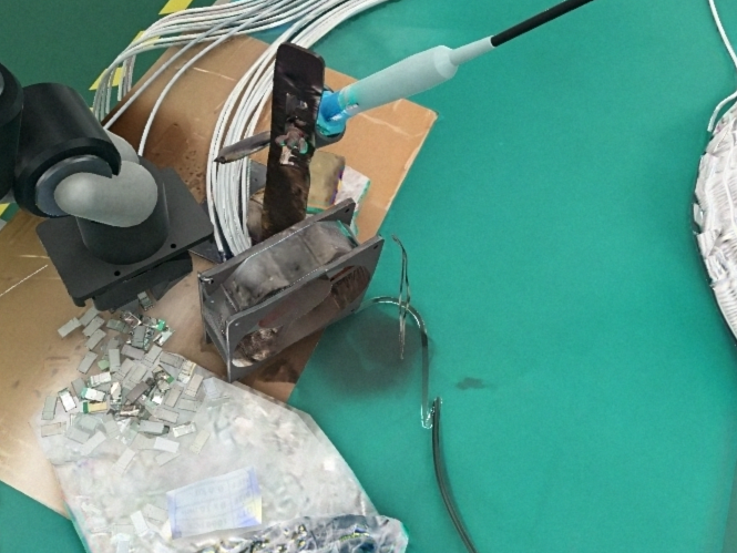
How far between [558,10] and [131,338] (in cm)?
37.9

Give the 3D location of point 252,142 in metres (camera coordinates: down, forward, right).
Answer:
(-0.091, 0.477, -0.080)

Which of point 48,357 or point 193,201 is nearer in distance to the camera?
point 193,201

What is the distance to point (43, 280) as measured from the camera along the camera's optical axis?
0.546m

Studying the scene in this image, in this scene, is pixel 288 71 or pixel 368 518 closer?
pixel 288 71

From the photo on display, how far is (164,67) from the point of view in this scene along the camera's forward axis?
0.667 m

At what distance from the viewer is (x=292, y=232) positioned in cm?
46.3

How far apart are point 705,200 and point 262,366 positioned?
1.425 ft

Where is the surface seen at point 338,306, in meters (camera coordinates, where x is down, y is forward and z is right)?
(0.023, 0.551, -0.024)

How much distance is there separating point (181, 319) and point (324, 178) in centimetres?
15.8

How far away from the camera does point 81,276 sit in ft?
1.439

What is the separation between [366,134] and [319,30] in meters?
0.139

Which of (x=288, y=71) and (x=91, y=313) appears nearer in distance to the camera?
(x=288, y=71)

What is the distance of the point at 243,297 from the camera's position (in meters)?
0.452

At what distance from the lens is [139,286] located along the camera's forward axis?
46.6 centimetres

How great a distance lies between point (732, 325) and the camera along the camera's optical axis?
616 millimetres

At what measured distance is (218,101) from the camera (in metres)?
0.662
